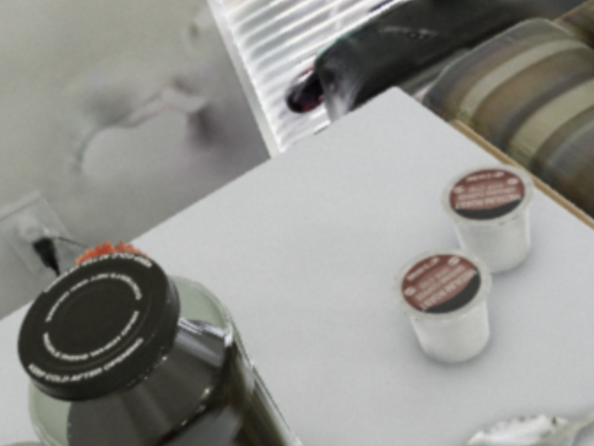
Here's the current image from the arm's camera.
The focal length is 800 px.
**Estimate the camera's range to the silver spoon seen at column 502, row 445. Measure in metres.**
0.400

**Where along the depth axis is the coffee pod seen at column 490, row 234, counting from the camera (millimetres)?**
454

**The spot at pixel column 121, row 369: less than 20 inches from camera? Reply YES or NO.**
YES.

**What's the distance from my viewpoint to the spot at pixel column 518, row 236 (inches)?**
18.2

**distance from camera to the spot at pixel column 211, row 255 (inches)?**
22.1

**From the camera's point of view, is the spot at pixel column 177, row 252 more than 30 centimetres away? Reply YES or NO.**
YES.

